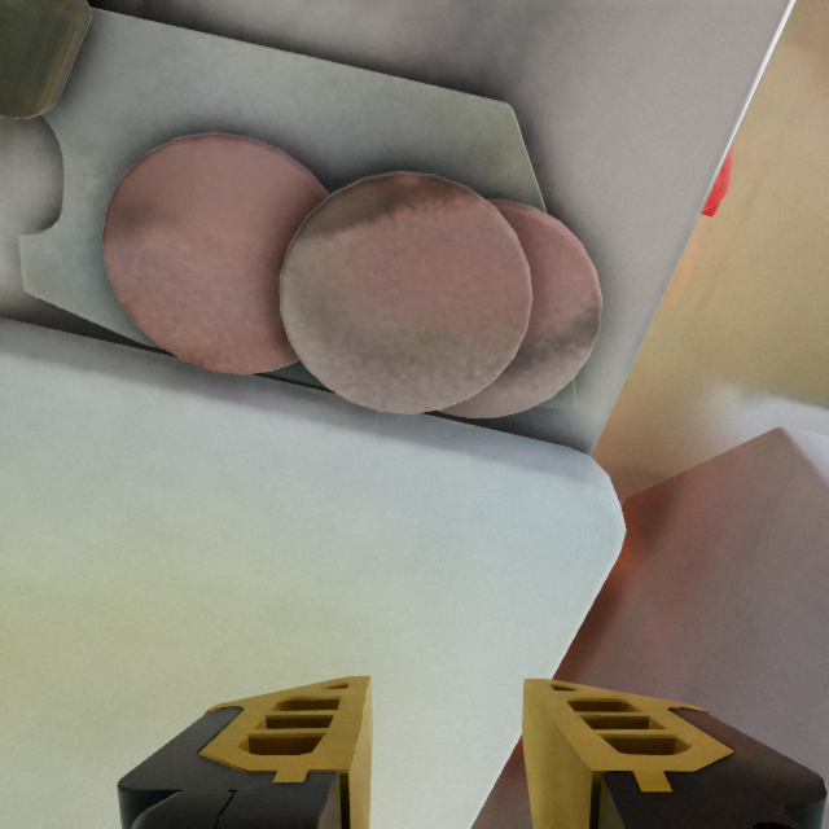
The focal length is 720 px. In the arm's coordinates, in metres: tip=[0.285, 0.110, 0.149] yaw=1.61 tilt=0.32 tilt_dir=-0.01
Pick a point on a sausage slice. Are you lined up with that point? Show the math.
Sausage slice: at (360, 277)
Going straight down, the gripper lands at: (441, 507)
Error right in the image ≈ -0.021 m
Error up in the image ≈ 0.069 m
Image right, in the arm's axes = (cos(yaw), sin(yaw)) = (cos(1.61), sin(1.61)) = (-0.039, 0.999)
Image up, in the arm's axes = (-sin(yaw), cos(yaw)) = (-0.999, -0.039)
Move = error right × image right + error up × image up = -0.021 × (-0.039, 0.999) + 0.069 × (-0.999, -0.039) = (-0.068, -0.024) m
New position = tip + move = (0.285, 0.110) + (-0.068, -0.024) = (0.217, 0.086) m
Length of the move = √((-0.068)² + (-0.024)²) = 0.072 m
Lined up (within 0.02 m)? 0.072 ≥ 0.02, so no
